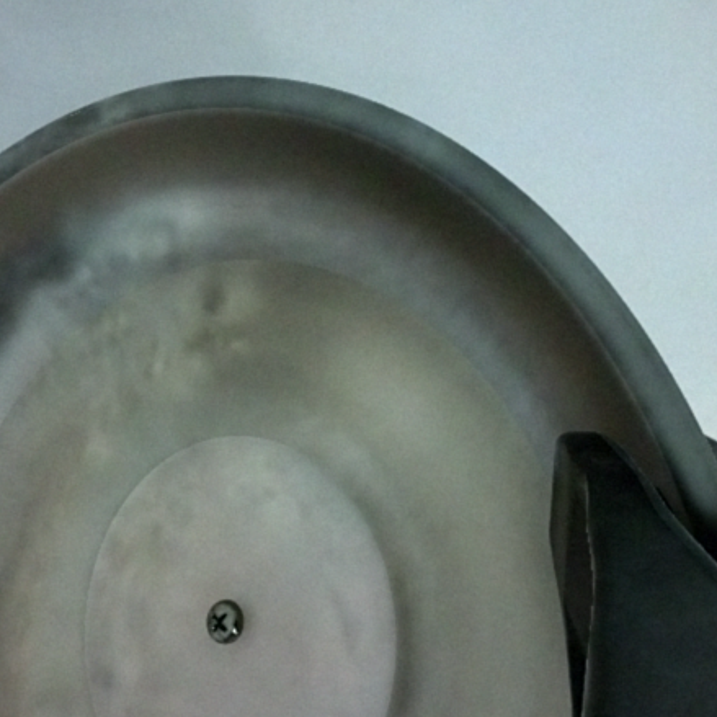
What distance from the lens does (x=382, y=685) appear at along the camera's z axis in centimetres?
15.6

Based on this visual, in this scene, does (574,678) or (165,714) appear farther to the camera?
(165,714)

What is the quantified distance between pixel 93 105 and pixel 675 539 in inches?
5.38

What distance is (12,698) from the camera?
0.617 feet

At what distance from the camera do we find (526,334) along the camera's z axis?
0.134 meters

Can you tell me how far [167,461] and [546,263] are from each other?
117 millimetres

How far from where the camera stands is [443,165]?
11.8cm

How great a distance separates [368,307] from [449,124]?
0.102m

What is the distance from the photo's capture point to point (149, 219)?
0.181m

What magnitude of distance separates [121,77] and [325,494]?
14.7cm

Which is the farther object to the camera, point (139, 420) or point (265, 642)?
point (139, 420)

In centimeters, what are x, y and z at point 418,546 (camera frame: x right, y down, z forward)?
(1.2, 3.6, 15.3)

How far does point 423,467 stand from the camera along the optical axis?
15.3 centimetres

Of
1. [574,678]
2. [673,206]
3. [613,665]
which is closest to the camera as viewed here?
[613,665]

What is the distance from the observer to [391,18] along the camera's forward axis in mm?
203

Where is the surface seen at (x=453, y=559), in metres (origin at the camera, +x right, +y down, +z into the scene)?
(0.018, 0.037, 0.148)

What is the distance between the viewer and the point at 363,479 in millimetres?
163

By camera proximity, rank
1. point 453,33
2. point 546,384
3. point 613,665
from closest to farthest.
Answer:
point 613,665 → point 546,384 → point 453,33

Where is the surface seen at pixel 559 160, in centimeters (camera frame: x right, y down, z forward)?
(6.6, -6.5, 25.0)

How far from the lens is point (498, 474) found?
0.145 m

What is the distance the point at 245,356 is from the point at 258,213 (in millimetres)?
34

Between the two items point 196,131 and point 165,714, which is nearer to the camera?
point 196,131

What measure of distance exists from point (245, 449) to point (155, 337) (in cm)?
3.7
